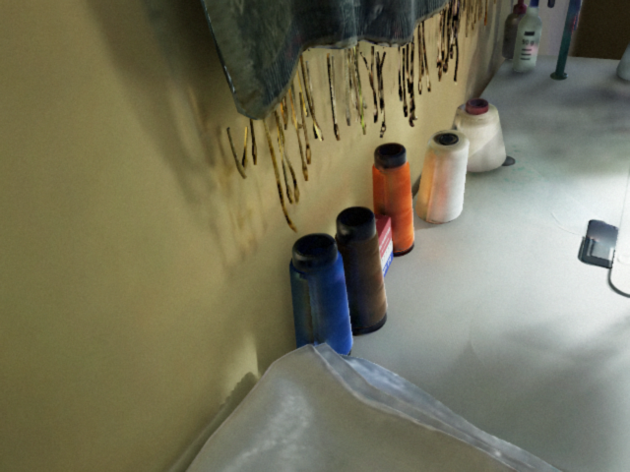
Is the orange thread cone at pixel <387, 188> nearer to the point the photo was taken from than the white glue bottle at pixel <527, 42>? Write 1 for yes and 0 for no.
1
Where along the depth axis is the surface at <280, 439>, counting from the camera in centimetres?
35.2 cm
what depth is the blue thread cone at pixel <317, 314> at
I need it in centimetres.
40.8 cm
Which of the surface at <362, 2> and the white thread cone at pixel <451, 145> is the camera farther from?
the white thread cone at pixel <451, 145>
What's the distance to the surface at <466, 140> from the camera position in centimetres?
53.9 cm
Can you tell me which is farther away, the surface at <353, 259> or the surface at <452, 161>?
the surface at <452, 161>
